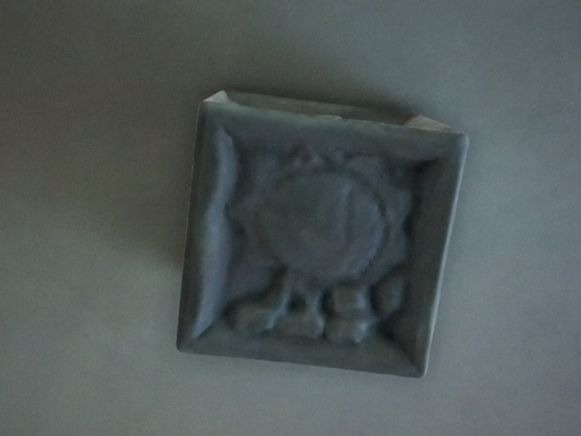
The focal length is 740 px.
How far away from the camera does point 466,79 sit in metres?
0.20

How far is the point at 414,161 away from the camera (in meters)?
0.15

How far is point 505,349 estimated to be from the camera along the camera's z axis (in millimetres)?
217

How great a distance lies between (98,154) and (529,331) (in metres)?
0.13

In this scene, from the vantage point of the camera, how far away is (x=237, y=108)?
14.6cm

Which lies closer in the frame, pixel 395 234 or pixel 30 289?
pixel 395 234

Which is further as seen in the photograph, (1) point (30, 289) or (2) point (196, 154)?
(1) point (30, 289)

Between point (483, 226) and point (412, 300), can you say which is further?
point (483, 226)

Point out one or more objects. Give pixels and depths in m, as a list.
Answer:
- gray block (308, 238): 0.153 m

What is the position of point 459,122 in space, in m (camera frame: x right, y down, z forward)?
(0.046, -0.026, 0.203)

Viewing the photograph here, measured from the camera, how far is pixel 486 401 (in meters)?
0.22

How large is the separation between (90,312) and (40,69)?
0.07 meters

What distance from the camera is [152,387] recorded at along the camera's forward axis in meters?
0.22

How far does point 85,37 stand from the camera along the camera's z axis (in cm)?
19.6

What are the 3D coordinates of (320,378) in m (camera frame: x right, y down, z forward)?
(0.009, 0.047, 0.218)

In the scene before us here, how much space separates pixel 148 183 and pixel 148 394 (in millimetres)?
63

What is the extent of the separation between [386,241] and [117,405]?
0.11 m

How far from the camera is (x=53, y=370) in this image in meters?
0.21
